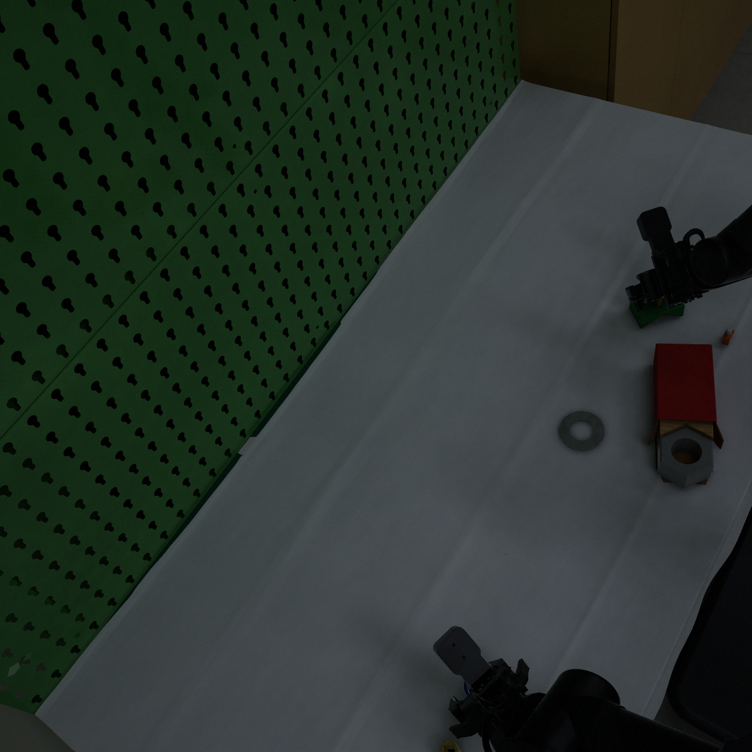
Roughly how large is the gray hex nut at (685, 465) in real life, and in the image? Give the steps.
Physical size ~ 10.8 cm
Edge pixels: (685, 426), (685, 488)
Size in the image = 488 - 426 = 62 px
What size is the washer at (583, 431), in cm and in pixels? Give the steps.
Physical size ~ 8.2 cm
Edge pixels: (559, 431), (604, 431)
Size in the image = 604 - 559 = 45 px
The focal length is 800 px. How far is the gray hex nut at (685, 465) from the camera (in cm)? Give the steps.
Depth = focal length * physical size / size in the image = 800 * 10.8 / 62 = 139.4 cm
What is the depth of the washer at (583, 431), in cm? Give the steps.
Depth = focal length * physical size / size in the image = 800 * 8.2 / 45 = 145.8 cm
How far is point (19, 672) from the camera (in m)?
1.343
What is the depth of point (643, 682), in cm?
124.8
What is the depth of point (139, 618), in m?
1.478
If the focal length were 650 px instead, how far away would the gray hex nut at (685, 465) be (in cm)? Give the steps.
Depth = focal length * physical size / size in the image = 650 * 10.8 / 62 = 113.2 cm
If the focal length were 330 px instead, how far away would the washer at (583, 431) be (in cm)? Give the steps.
Depth = focal length * physical size / size in the image = 330 * 8.2 / 45 = 60.1 cm
